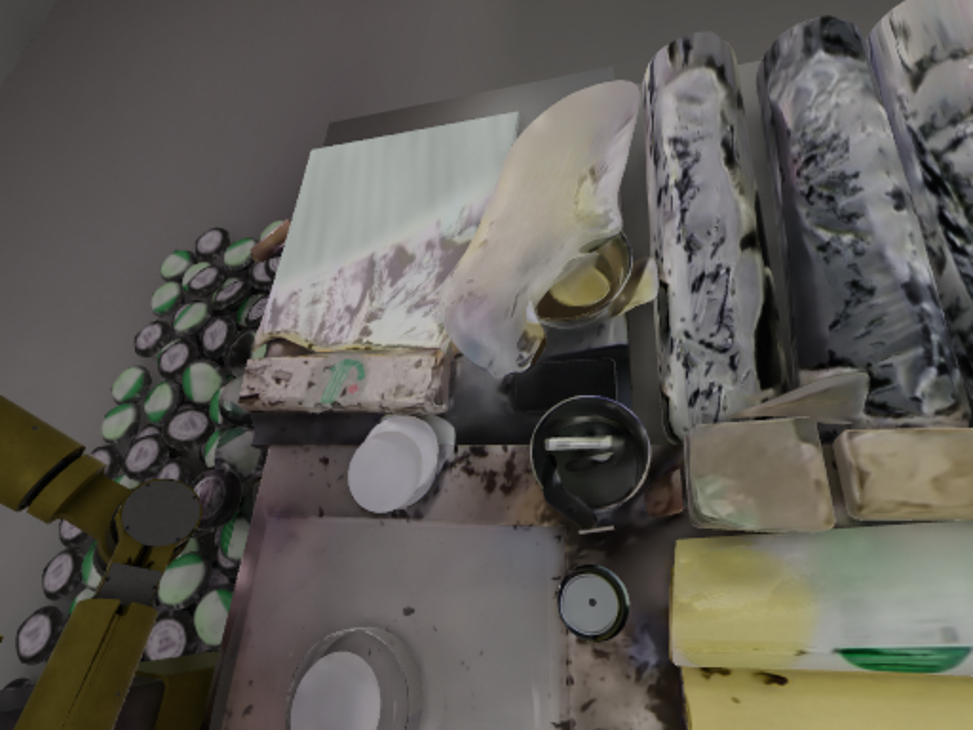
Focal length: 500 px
the white disc at 390,459 real width: 13.4 centimeters.
Euclidean distance the white plastic bag at 574,141 to the white disc at 390,459: 66.7 centimeters.
the white plastic bag at 574,141 camera range: 92.7 centimeters.
closest between the translucent rectangular sheet at 438,588 and the beige-grey block at 789,470: The beige-grey block.
